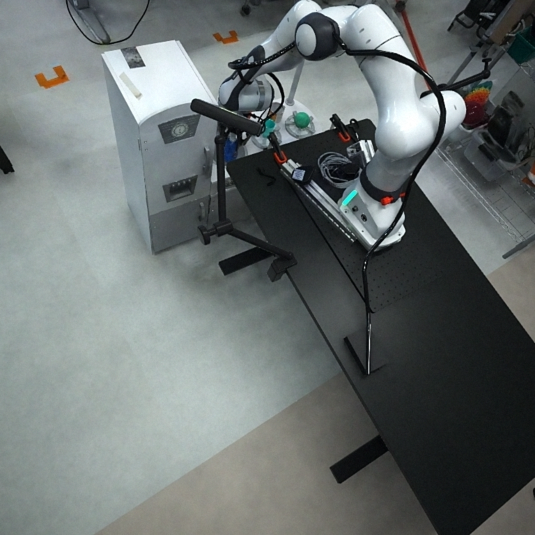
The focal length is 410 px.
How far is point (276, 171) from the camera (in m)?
1.356
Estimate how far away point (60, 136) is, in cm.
206.6
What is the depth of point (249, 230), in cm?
205.2
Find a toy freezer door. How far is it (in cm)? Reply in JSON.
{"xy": [168, 227], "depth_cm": 172.8}
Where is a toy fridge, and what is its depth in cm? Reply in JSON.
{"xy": [180, 182], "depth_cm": 148.1}
